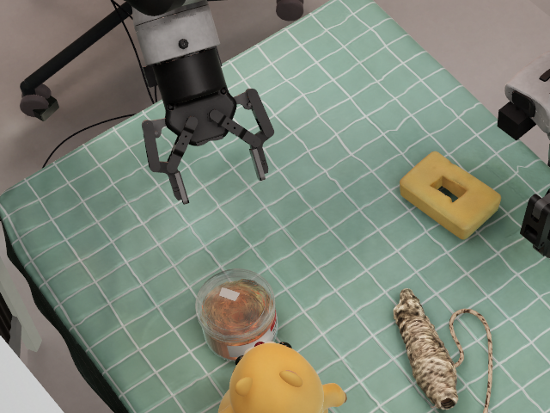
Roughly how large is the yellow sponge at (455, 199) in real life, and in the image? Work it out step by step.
Actual size ≈ 11.3 cm
Opposite edges: (413, 167), (485, 221)
Size in the image = √((485 − 413)² + (221 − 167)²) = 90 px
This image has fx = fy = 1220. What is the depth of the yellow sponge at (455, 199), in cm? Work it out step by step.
Depth = focal length × actual size / size in the image = 1220 × 11.3 / 90 = 153.2 cm
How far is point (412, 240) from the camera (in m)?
1.49
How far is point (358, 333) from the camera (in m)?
1.42
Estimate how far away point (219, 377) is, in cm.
140.8
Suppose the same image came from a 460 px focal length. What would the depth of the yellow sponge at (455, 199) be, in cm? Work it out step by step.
Depth = focal length × actual size / size in the image = 460 × 11.3 / 90 = 57.8 cm
